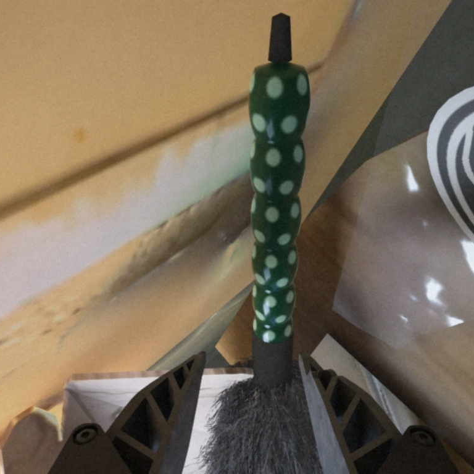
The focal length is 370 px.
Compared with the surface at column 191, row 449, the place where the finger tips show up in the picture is higher.
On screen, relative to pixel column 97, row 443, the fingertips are higher.
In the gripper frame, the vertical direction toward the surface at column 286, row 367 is down.
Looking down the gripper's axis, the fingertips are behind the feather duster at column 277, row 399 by 20 mm.
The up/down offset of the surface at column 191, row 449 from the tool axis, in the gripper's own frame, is 171 mm down.
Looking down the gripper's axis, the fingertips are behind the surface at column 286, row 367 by 20 mm.
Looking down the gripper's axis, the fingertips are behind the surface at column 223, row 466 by 31 mm.
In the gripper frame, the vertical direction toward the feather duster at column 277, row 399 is down.
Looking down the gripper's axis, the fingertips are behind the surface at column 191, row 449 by 119 mm.
